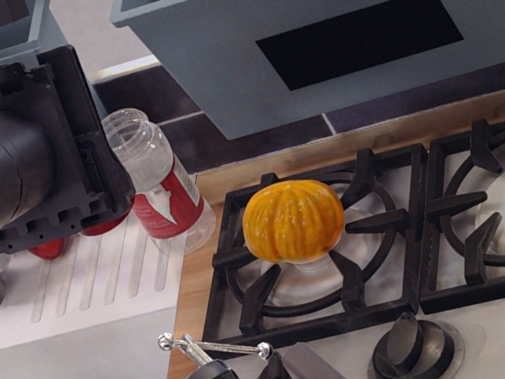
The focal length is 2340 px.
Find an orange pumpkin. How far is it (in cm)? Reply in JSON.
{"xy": [305, 218], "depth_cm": 137.0}
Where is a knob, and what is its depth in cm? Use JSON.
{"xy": [428, 350], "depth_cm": 130.6}
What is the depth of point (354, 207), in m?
1.432
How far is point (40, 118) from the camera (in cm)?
128.7
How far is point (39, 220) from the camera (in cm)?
130.7
